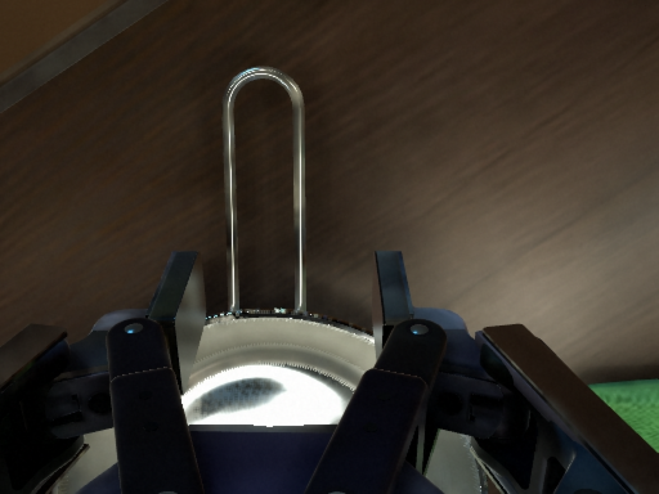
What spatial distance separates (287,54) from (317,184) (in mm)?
40

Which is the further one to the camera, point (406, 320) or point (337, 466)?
point (406, 320)

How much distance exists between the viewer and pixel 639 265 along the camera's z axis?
239 mm

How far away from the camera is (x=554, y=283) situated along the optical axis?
240mm

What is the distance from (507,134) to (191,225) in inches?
4.05

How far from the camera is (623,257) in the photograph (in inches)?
9.39

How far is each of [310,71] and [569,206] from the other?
0.091 m

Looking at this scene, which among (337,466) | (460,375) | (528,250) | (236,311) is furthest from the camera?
(528,250)

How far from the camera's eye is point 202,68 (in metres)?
0.224

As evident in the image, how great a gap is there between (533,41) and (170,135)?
0.373ft

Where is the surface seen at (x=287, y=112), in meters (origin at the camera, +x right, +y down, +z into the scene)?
(-0.013, -0.041, 0.227)

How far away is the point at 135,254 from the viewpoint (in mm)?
237

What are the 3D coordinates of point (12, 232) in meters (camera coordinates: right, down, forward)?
(-0.100, -0.005, 0.235)

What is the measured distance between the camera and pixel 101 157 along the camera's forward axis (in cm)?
22.9

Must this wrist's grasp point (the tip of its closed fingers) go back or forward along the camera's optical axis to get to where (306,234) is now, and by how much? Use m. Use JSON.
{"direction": "forward", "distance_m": 0.029}

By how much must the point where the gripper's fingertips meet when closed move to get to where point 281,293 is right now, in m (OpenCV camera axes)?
(-0.004, 0.006, 0.033)

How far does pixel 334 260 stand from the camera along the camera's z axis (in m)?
0.238

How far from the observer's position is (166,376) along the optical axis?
0.449ft

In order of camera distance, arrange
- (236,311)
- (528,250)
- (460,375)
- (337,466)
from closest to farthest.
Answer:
(337,466), (460,375), (236,311), (528,250)

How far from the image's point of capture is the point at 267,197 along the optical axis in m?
0.233

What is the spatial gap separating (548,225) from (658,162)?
38mm

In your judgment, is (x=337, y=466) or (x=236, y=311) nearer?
(x=337, y=466)

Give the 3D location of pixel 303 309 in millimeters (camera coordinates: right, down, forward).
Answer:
(-8, 18, 218)

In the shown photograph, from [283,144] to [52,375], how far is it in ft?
0.350

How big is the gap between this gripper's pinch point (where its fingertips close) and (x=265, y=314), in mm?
16

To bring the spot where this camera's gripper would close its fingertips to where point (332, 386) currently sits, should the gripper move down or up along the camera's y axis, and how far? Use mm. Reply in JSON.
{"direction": "down", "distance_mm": 37}

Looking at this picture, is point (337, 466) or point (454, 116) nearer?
point (337, 466)
